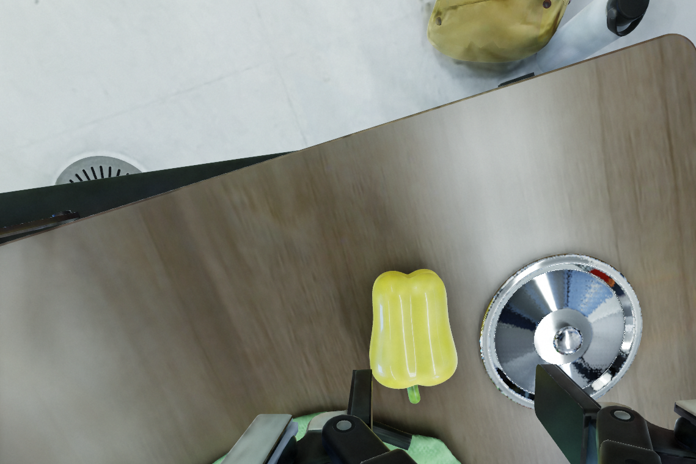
- gripper aperture needed for the yellow bell pepper?
A. 0.040 metres
B. 0.022 metres
- A
- Now find how far the silver pot lid near (552, 299) is from the yellow bell pepper near (409, 322).
A. 0.094 metres
B. 0.062 metres
C. 0.041 metres
D. 0.141 metres
- A
